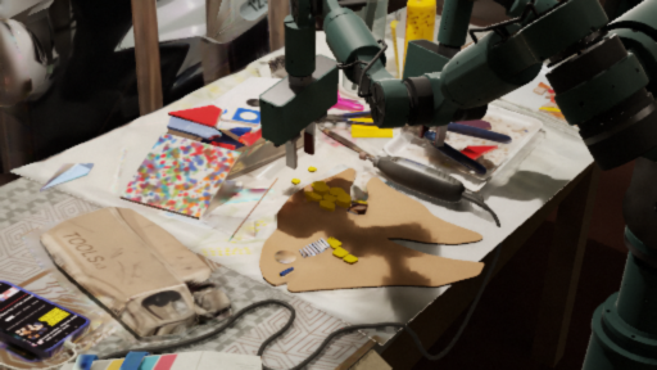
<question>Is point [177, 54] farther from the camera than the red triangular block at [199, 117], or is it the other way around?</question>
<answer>point [177, 54]</answer>
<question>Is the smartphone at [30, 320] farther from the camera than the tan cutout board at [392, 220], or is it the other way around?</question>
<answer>the tan cutout board</answer>
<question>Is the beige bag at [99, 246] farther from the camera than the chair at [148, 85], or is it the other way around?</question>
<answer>the chair</answer>
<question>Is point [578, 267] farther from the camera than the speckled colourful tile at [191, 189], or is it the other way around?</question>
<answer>point [578, 267]</answer>
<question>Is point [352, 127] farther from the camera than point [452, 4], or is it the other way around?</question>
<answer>point [352, 127]</answer>
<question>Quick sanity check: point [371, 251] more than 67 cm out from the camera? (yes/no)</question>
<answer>yes</answer>
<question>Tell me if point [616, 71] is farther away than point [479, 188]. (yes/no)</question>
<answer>no</answer>
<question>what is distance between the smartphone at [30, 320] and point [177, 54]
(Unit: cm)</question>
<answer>about 183 cm</answer>
